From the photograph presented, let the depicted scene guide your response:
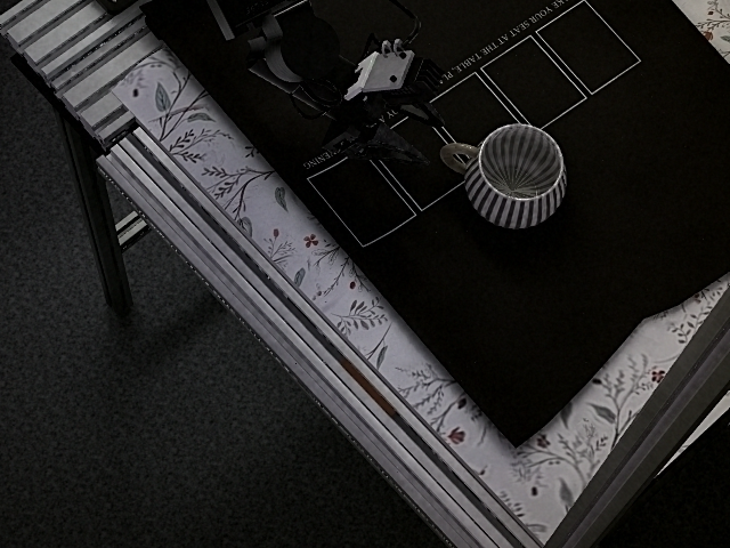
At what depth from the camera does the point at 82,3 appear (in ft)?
5.66

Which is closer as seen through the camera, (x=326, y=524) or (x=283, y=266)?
(x=283, y=266)

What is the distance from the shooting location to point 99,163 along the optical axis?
1.67 metres

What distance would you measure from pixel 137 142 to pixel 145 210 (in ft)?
0.27

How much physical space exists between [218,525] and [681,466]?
2.172 feet

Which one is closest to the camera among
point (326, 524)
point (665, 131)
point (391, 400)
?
point (391, 400)

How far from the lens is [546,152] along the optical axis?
1.65 meters

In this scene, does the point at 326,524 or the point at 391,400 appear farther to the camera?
the point at 326,524

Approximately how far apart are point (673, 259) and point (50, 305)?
3.601 feet

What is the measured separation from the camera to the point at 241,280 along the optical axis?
1627 mm

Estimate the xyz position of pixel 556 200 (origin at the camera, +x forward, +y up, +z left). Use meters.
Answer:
(1.606, 0.074, -0.192)

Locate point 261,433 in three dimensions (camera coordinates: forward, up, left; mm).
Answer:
(2347, -234, 152)

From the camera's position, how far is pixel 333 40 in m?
1.47

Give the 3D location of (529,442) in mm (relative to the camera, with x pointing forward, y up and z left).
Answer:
(1564, -165, -162)

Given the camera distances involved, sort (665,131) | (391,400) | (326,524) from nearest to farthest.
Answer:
(391,400) < (665,131) < (326,524)

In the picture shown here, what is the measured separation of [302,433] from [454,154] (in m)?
0.78

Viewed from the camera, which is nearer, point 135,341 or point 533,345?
point 533,345

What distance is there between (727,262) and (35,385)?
1.13 metres

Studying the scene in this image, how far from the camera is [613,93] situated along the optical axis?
171.8 centimetres

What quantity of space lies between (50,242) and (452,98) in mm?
945

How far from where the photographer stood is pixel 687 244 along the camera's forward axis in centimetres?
165.4

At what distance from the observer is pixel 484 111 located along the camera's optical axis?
1.70 metres

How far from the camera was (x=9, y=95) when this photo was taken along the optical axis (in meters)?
2.53
